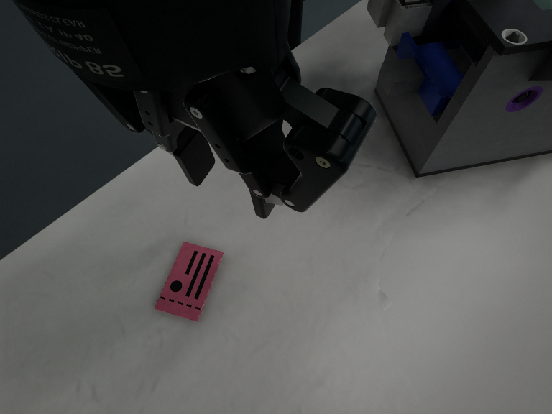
**Is pixel (463, 106) nearer than 10 centimeters to the camera or not? Format: JSON**
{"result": false}

**Need depth of pixel (190, 279) from the camera. Answer in centimetres. Format: JSON**
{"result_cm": 27.2}

**please estimate depth for the ticket near (185, 281)
Answer in centimetres. Format: JSON**
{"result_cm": 27.1}

**From the camera's point of view, which is nearer: pixel (539, 413) or pixel (498, 262)? Format: JSON**
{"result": "pixel (539, 413)"}

**Using depth, how far is pixel (148, 265) from the ticket near (185, 281)? Answer in centimetres. Format: JSON**
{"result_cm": 3.5}

